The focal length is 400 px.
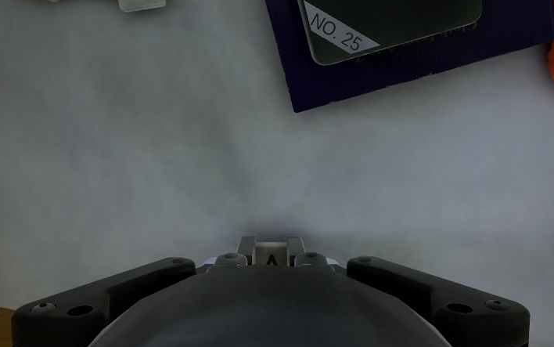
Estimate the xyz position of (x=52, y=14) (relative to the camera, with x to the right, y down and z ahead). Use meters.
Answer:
(-0.100, -0.070, 0.176)

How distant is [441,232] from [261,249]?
92 millimetres

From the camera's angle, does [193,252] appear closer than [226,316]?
No

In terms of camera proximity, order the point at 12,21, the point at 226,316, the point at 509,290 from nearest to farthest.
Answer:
the point at 226,316 → the point at 12,21 → the point at 509,290

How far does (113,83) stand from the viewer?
0.603 ft

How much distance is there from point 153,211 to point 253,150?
0.195 ft

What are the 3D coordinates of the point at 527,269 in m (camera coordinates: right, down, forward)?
(0.129, 0.049, 0.209)

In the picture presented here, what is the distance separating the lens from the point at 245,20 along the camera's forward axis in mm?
177

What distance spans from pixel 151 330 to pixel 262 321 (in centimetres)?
1.3

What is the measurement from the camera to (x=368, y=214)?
0.658 feet

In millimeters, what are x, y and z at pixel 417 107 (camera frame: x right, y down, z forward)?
(65, -31, 187)

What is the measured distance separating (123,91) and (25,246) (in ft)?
0.32

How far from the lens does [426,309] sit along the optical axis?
0.383ft

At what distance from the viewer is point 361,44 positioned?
0.419 feet

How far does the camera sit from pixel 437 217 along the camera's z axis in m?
0.20

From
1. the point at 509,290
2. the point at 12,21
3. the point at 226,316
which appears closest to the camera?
the point at 226,316

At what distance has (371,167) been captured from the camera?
19.4cm

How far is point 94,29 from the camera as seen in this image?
178 millimetres

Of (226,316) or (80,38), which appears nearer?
(226,316)

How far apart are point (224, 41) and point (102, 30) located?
5.5cm

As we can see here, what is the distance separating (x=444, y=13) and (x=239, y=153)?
0.346 feet

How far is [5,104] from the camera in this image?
18.6cm

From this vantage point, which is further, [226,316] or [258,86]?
[258,86]
